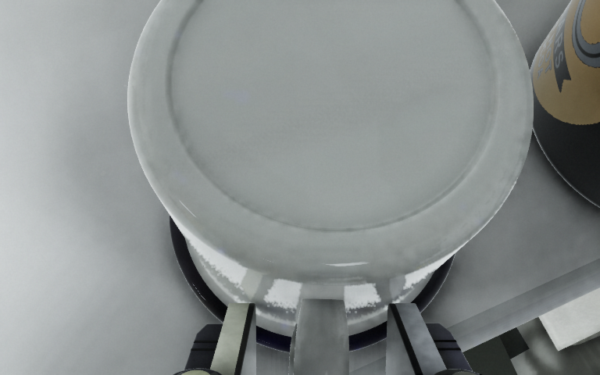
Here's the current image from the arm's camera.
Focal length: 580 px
Along the tool's pointing axis, how far past the tip is pixel x=120, y=0? Approximately 89 mm
Under 100 mm from my fingertips to pixel x=570, y=355? No
Right or left: which way to slide the gripper toward pixel x=120, y=0? Left
